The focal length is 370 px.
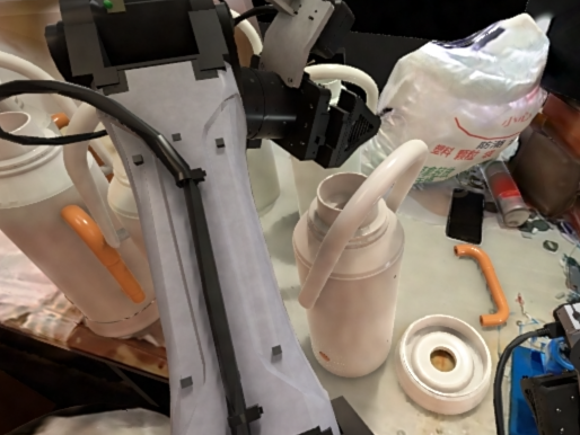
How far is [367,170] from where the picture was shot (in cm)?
95.7

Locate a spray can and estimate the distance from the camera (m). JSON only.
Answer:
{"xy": [502, 194], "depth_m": 0.794}

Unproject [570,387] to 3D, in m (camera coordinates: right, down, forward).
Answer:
(0.235, 0.142, 0.261)

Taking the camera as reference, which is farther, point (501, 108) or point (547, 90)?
point (547, 90)

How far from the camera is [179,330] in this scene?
149mm

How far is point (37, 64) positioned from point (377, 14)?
1289 millimetres

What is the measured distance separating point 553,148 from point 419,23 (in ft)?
3.37

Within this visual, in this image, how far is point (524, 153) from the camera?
826mm

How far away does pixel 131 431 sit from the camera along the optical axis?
617 mm

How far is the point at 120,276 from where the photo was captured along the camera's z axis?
592 mm

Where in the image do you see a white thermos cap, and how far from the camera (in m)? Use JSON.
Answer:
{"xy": [447, 391], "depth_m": 0.543}

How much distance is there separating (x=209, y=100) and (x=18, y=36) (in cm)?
152.1

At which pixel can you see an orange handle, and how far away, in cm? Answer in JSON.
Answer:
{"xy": [500, 303], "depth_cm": 62.9}

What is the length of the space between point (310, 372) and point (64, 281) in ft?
1.98

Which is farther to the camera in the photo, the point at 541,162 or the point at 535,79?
the point at 541,162

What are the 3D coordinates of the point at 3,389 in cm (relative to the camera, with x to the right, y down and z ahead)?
(-79.0, 50.2, 122.8)

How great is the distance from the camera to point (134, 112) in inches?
6.90

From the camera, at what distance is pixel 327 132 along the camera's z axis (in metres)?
0.32

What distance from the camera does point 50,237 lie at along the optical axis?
1.893ft

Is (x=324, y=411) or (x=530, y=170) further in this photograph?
(x=530, y=170)
